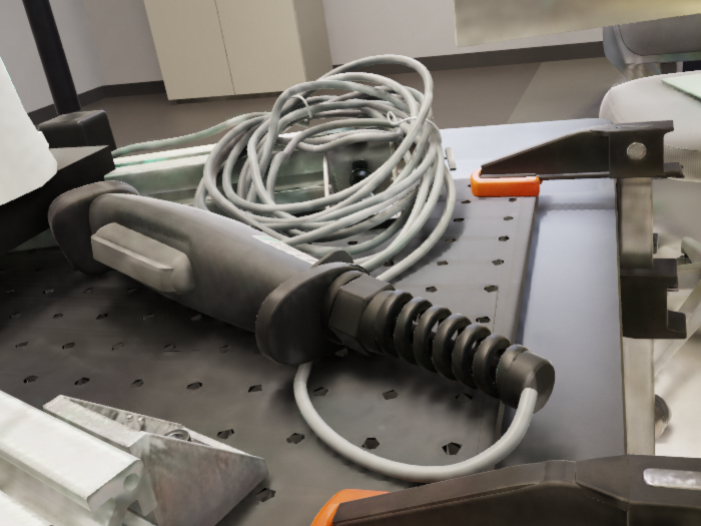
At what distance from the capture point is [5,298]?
374 mm

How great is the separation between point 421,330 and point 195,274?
108 mm

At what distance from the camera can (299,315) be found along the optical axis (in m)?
0.253

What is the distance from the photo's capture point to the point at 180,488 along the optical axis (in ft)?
0.619

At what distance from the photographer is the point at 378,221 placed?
34.5 cm

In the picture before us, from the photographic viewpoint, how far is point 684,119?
41.54 inches

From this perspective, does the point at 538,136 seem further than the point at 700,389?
No

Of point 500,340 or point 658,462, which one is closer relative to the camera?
point 658,462

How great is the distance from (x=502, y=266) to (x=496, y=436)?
106 millimetres

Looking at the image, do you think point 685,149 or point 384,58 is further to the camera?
point 685,149

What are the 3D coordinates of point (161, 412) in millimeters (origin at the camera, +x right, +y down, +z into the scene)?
(-67, 53, 257)

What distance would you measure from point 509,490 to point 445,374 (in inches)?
3.00

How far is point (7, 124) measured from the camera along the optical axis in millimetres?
347

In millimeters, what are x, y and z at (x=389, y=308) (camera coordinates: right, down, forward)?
(13, 15, 244)

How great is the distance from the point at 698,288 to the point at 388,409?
126.7cm

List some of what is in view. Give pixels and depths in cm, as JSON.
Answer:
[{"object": "coiled grey cable", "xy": [321, 226], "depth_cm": 33.7}, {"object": "enabling switch", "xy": [181, 241], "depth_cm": 30.2}]

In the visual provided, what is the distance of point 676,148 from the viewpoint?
3.296ft

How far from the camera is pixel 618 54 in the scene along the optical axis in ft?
4.571
